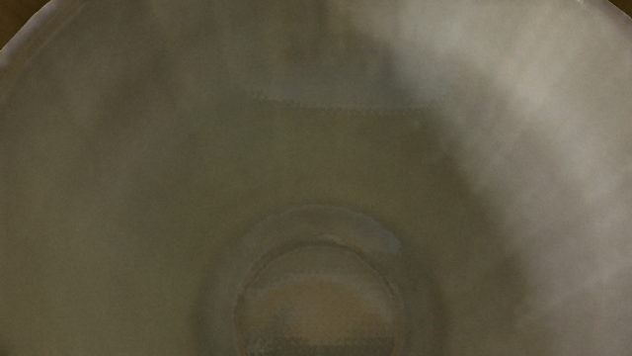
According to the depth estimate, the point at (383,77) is 9.3 cm from the camera.
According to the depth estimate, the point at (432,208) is 11.4 cm from the camera.
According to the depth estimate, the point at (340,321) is 12.6 cm from the camera.
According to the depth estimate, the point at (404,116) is 9.9 cm from the camera.
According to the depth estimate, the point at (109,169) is 7.2 cm from the camera.
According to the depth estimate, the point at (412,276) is 12.9 cm from the camera.
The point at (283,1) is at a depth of 7.8 cm.
